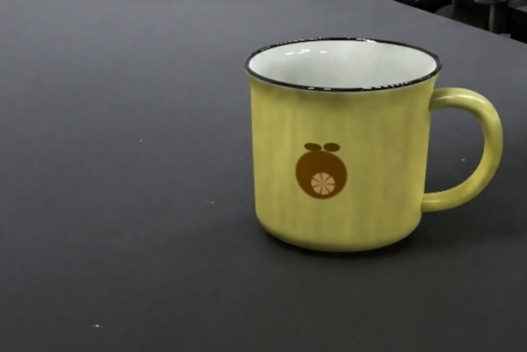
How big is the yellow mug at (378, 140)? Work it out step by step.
Physical size ≈ 11.9 cm
Opposite edges: (252, 151), (502, 131)
Apparent size = √((502 − 252)² + (151 − 131)²) = 251 px
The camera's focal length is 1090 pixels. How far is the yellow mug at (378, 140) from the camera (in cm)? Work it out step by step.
Depth = focal length × physical size ÷ apparent size = 1090 × 11.9 ÷ 251 = 51.7 cm
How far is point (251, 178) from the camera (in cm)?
63.3
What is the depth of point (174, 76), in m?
0.84
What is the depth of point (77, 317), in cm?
48.5
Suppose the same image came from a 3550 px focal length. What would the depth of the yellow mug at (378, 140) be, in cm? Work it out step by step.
Depth = focal length × physical size ÷ apparent size = 3550 × 11.9 ÷ 251 = 168.3 cm
